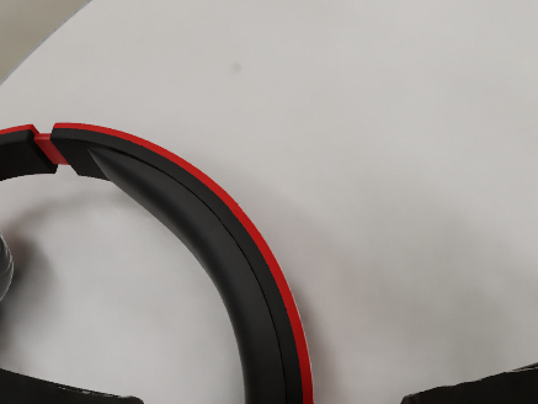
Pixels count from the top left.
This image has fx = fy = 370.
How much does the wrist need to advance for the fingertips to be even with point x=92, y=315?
5.6 cm
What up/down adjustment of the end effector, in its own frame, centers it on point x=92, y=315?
1.1 cm down
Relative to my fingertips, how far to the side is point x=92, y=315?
6.8 cm to the left
